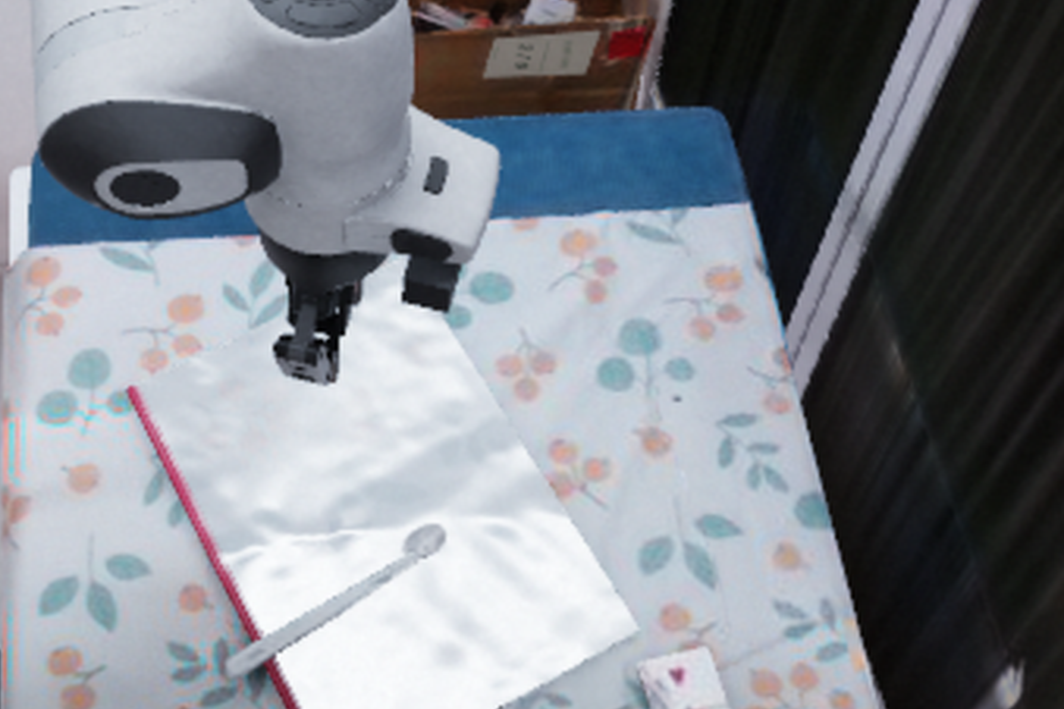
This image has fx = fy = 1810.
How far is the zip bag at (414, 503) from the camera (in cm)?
131.0
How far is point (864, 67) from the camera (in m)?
1.607
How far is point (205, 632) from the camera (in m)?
1.250
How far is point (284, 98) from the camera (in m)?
0.809
